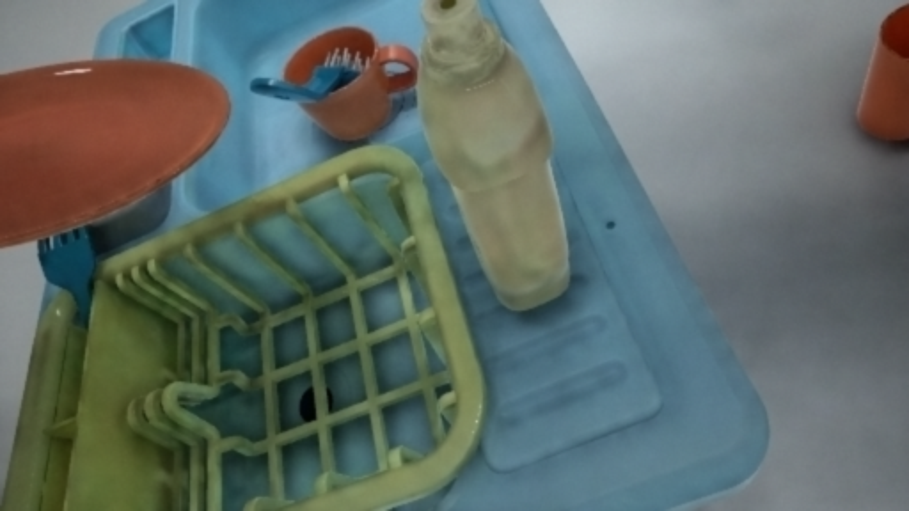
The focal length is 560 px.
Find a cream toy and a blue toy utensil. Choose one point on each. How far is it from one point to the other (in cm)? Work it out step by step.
Cream toy: at (473, 141), depth ≈ 12.1 cm
Blue toy utensil: at (327, 77), depth ≈ 30.6 cm
Gap in the image plane ≈ 10.4 cm
Depth gap = 30.6 - 12.1 = 18.5 cm
Distance = √(gap in the image plane² + depth gap²) = √(10.4² + 18.5²) = 21.2 cm
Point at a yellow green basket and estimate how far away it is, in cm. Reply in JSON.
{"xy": [75, 401], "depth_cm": 23.3}
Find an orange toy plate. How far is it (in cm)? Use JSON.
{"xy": [70, 167], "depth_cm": 14.3}
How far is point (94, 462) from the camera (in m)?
0.207
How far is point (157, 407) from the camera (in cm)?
22.2
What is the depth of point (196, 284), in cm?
26.4
